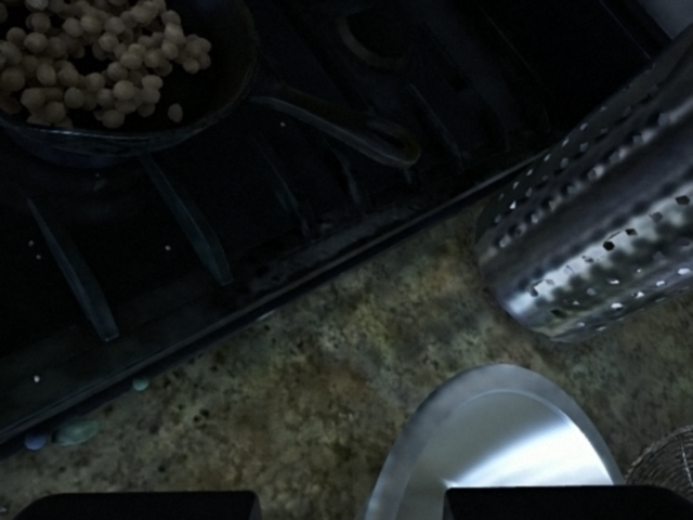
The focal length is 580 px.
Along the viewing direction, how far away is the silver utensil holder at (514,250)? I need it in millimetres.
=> ~360mm.
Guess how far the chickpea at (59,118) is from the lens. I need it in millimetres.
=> ~257mm.
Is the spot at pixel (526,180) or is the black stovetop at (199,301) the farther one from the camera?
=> The spot at pixel (526,180).
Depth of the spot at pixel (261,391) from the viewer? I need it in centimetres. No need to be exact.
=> ~29cm.
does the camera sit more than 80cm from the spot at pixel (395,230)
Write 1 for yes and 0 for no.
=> 0
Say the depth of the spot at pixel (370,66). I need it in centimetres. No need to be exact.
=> ~46cm.
